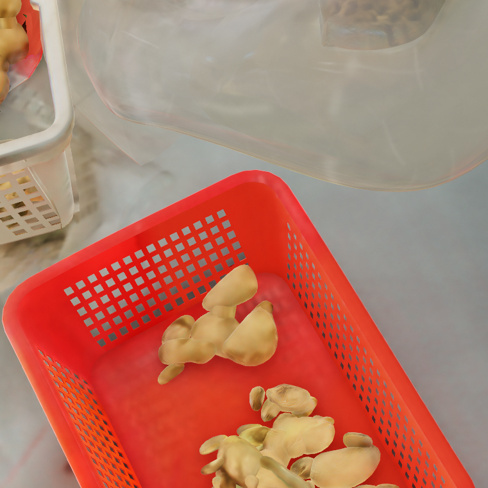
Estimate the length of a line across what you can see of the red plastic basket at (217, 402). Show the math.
Actual size ≈ 23.5 cm
Edges: (73, 473), (375, 322)
Size in pixels = sqrt((375 - 73)^2 + (473 - 322)^2) = 338 px
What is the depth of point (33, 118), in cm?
135.3
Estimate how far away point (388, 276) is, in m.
1.208
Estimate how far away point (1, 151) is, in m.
1.134
